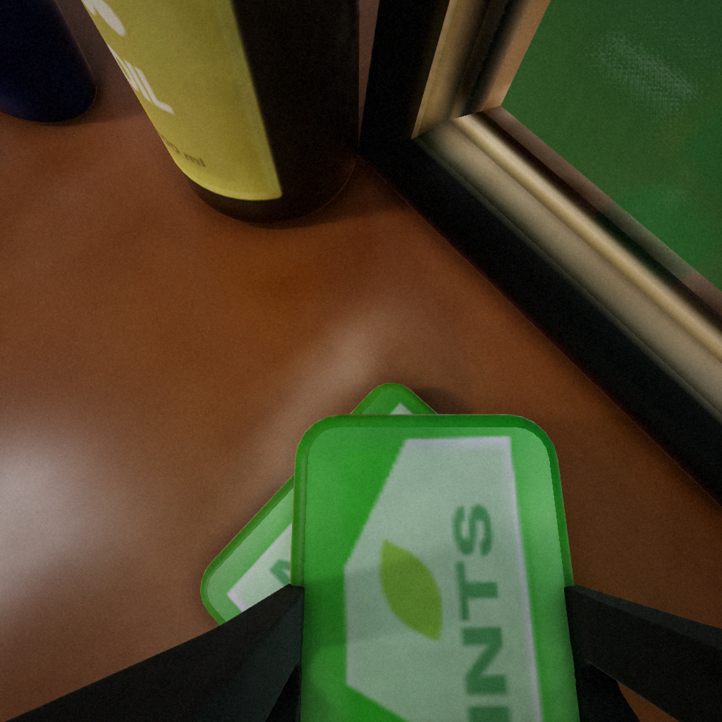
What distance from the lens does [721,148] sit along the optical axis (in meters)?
0.096

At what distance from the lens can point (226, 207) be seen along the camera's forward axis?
0.156 metres

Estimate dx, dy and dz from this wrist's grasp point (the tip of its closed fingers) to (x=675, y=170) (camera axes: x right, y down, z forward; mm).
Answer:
(68, -99, 24)

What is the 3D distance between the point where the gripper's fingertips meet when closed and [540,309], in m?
0.106

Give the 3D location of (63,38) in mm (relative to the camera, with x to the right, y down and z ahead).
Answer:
(-118, -128, 161)

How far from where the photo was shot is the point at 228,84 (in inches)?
4.11

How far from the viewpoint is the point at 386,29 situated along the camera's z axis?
124 mm

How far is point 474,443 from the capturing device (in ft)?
0.259

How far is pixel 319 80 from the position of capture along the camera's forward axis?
11.4cm

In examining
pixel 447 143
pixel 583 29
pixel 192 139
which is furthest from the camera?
pixel 447 143

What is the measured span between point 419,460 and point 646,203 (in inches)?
3.99

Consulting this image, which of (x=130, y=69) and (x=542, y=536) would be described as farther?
(x=130, y=69)

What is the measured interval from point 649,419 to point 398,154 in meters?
0.130

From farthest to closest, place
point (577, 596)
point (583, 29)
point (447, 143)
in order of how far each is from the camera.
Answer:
point (447, 143) → point (583, 29) → point (577, 596)

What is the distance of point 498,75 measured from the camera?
0.125m

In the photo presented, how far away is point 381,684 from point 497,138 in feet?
0.503

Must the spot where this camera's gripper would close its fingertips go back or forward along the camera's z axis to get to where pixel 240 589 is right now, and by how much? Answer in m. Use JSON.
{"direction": "forward", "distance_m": 0.030}

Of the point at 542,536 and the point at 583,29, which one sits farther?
the point at 583,29

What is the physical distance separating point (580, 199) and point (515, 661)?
12.6 centimetres

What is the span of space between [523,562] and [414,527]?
0.067 ft

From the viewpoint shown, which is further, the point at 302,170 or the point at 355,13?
the point at 302,170

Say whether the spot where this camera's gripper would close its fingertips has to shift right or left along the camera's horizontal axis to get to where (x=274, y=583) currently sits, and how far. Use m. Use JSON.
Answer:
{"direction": "left", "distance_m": 0.037}

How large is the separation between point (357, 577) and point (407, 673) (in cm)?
1.7

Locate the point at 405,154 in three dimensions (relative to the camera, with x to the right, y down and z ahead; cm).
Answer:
(1.7, -7.8, 15.4)

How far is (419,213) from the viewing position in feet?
0.534

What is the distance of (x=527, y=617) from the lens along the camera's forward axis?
2.78 inches

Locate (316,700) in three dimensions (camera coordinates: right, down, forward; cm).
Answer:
(-0.7, 5.6, 6.7)
